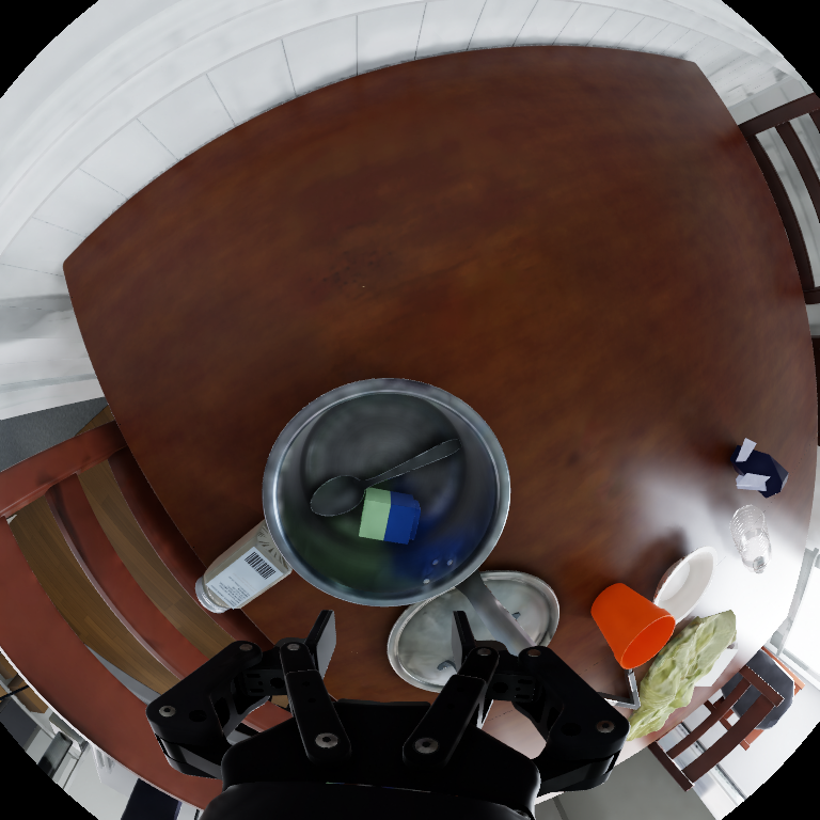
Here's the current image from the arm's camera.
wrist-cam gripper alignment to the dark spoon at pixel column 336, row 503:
left 5.1 cm, up 4.5 cm
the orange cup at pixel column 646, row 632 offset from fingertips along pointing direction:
15.4 cm
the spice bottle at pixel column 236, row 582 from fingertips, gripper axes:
left 13.6 cm, down 2.5 cm, forward 9.0 cm
